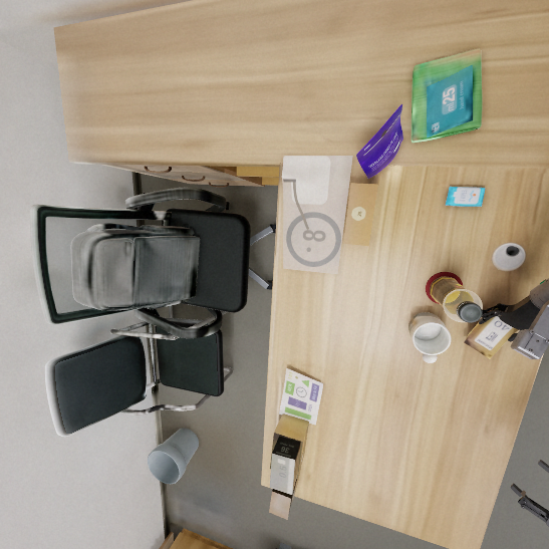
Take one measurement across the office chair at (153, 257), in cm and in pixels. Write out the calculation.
True size ≈ 57.4 cm
Opposite edges: (153, 191), (153, 324)
Size in the image = 324 - 191 = 133 px
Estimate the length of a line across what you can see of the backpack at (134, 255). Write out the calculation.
True size ≈ 33.3 cm
Opposite edges: (134, 226), (134, 308)
Size in the image = 308 - 226 = 82 px
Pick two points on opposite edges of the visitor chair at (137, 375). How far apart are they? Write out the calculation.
True size ≈ 48.1 cm
Opposite edges: (127, 326), (146, 414)
Size in the image = √((146 - 127)² + (414 - 326)²) = 90 px
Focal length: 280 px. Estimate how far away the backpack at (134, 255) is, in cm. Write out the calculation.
Depth = focal length · true size / size in the image = 280 · 33.3 / 82 = 113.7 cm
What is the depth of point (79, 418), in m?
1.317
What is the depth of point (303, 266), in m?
0.872
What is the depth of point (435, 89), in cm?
66.1
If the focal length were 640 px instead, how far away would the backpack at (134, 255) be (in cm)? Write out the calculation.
Depth = focal length · true size / size in the image = 640 · 33.3 / 82 = 259.9 cm
